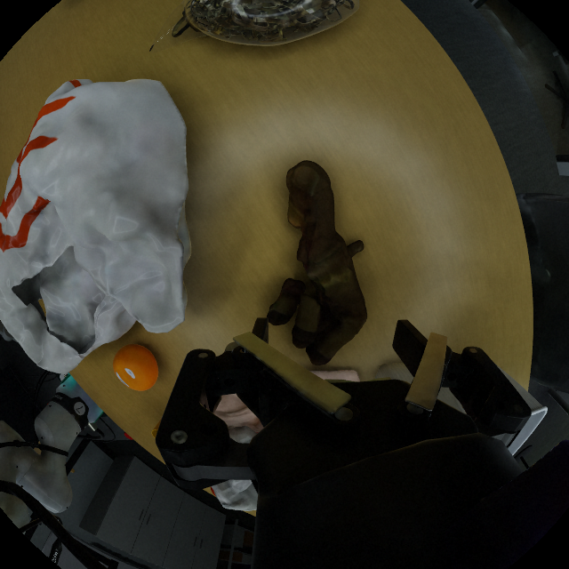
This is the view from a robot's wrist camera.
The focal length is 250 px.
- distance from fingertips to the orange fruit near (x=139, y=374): 29.5 cm
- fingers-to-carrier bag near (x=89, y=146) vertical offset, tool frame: up 15.1 cm
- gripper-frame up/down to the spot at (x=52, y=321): down 6.4 cm
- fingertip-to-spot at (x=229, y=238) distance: 17.5 cm
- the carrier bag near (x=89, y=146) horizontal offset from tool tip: left 20.9 cm
